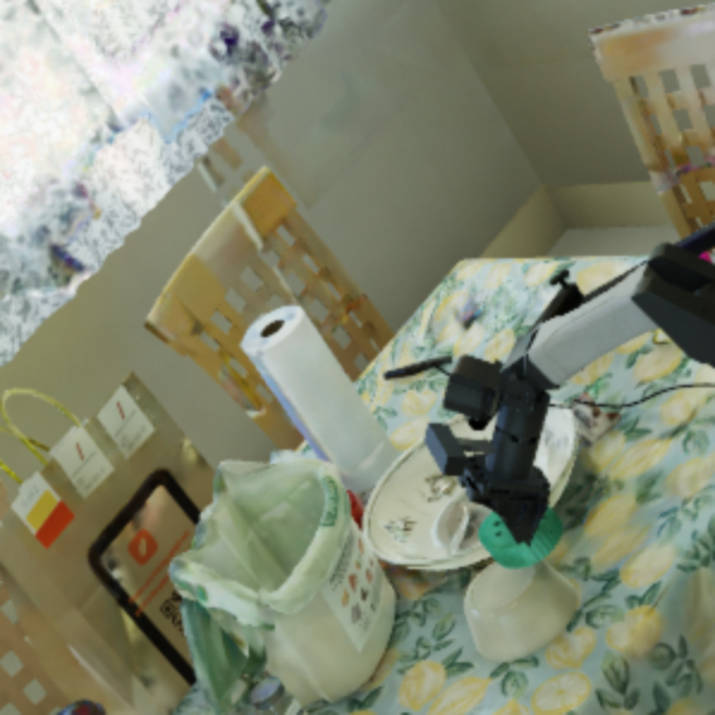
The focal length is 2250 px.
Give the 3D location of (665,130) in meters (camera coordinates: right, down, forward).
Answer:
(0.506, -0.373, 3.677)

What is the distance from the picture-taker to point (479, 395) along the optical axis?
8.733 feet

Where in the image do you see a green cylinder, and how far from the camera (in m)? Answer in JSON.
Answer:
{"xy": [546, 534], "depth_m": 2.762}

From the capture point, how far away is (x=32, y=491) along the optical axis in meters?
3.014

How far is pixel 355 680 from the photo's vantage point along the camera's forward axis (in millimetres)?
2912

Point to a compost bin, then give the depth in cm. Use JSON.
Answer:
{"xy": [292, 584], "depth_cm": 280.0}

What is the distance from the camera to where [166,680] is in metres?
3.112

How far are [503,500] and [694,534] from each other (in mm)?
269

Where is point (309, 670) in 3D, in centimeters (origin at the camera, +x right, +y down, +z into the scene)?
(-6.1, 40.2, 288.7)

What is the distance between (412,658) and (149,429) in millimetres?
519

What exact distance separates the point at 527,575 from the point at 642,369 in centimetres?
48.6

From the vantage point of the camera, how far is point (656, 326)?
246.9 centimetres

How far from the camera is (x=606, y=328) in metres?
2.512

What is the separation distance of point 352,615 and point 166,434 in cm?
43.7

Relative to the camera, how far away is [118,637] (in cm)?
307.2

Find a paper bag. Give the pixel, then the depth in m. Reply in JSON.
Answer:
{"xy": [106, 637], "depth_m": 3.060}

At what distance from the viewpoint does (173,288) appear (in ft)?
12.369
